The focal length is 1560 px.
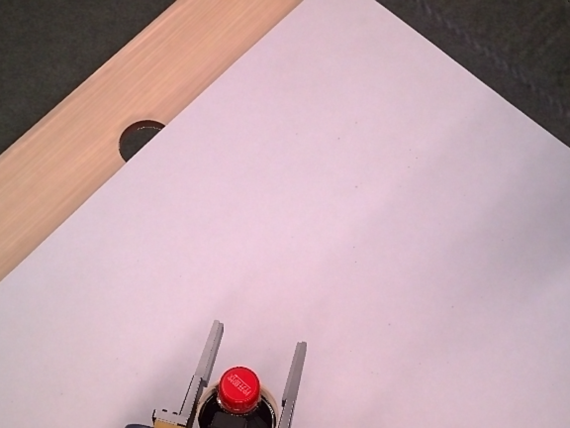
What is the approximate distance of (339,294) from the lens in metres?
1.351

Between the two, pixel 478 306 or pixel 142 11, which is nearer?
pixel 478 306

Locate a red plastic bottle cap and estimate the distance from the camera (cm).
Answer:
[244,393], 112.8 cm

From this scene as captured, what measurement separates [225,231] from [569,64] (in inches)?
40.13

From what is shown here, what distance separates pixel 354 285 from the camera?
1.355 m

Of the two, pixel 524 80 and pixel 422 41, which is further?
pixel 524 80

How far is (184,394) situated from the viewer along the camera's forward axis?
1307mm

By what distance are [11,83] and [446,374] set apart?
1085mm

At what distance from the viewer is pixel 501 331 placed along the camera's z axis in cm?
134.0

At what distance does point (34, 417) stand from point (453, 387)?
352mm

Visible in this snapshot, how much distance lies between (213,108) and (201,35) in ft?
0.312

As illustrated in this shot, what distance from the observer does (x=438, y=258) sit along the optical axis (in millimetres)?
1369

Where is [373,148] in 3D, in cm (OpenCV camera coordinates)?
(8.0, -6.0, 141.5)

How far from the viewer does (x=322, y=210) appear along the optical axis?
1.386m

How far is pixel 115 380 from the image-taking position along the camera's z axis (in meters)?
1.311

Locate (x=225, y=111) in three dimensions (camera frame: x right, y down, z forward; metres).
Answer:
(-0.055, -0.094, 1.428)

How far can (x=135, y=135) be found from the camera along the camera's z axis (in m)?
2.184

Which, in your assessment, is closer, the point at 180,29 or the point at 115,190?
the point at 115,190
